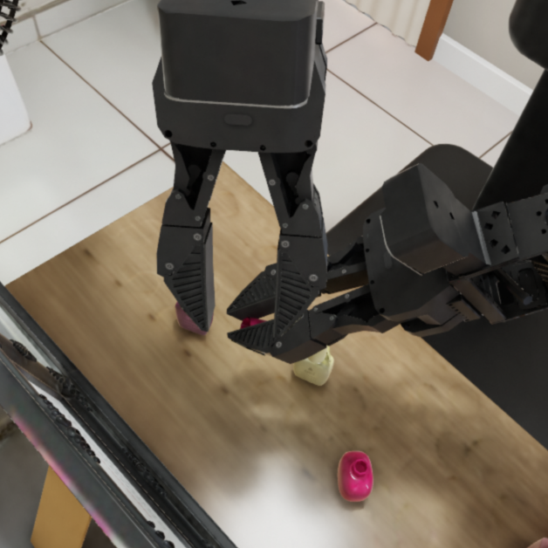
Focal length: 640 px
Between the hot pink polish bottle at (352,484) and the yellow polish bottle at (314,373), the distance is 11 centimeters.
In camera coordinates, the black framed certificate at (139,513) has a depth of 35 centimeters.
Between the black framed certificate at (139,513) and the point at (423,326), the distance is 22 centimeters.
